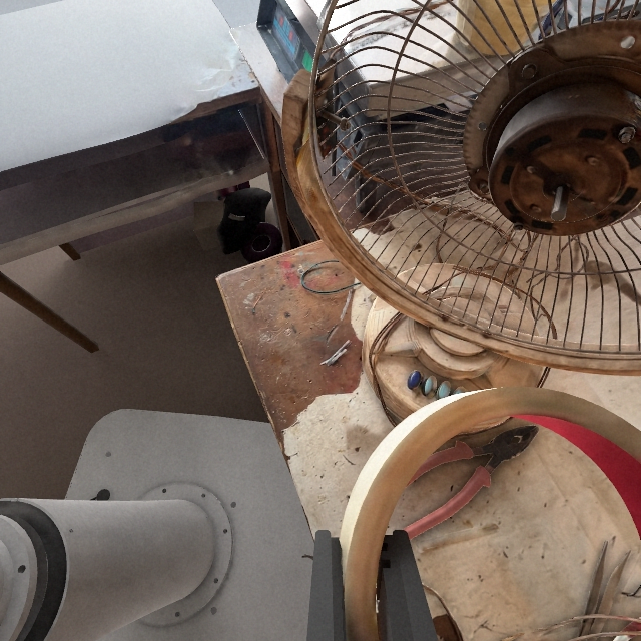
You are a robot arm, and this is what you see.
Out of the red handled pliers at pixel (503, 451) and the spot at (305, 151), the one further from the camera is the red handled pliers at pixel (503, 451).
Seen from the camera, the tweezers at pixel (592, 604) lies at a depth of 15.3 inches.
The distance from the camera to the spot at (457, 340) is 17.1 inches.
